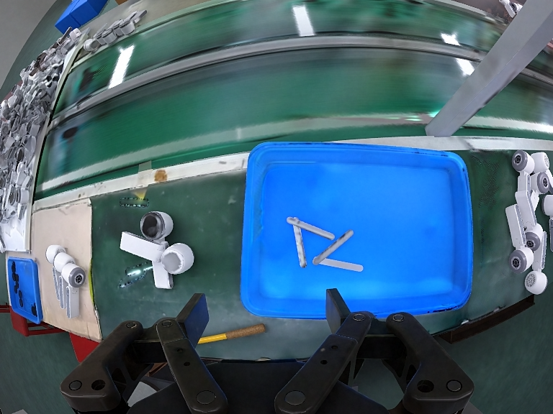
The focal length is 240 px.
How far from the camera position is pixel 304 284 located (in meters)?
0.445

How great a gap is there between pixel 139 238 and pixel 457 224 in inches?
26.78

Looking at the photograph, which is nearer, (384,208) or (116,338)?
(116,338)

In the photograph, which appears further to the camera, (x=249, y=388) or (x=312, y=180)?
(x=312, y=180)

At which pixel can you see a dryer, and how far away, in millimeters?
(173, 256), 419 millimeters

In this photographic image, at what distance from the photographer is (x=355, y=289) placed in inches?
17.03

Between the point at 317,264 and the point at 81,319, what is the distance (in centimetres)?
69.3

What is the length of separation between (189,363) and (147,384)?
1.998 feet

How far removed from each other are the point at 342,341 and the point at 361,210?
1.343 ft

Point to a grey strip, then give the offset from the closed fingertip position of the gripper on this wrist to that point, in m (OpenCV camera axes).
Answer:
(343, 238), offset (0.138, -0.002, 0.295)

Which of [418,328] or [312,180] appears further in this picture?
[312,180]

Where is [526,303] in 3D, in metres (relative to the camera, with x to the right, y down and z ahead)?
(1.145, 0.443, 0.588)

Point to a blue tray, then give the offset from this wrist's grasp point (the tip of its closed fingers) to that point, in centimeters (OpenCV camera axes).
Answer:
[31,295], offset (-93.9, 27.7, 36.9)

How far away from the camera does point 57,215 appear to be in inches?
21.77

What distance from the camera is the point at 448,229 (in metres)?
0.427

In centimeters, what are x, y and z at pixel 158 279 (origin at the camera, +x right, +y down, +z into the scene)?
(-25.7, 15.9, 45.8)

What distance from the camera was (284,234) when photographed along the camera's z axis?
0.467 metres

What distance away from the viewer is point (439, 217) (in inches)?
17.07

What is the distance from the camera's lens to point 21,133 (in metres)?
0.562

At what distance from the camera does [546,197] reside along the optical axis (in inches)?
14.44
